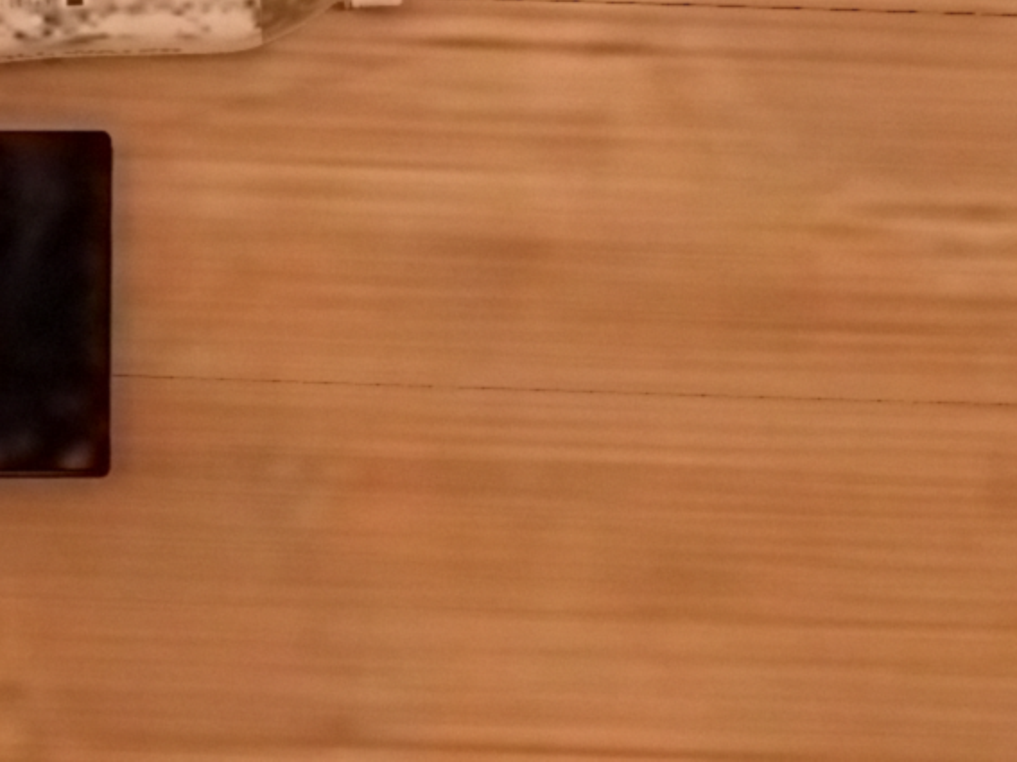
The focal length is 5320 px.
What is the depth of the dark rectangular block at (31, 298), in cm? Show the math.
Real size ≈ 13.0 cm
Edges: (31, 131), (31, 478)
Apparent size = 478 - 131 = 347 px
Depth = focal length * real size / apparent size = 5320 * 13.0 / 347 = 199.3 cm
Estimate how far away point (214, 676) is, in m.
2.01
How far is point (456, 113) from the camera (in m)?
2.05
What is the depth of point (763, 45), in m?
2.06
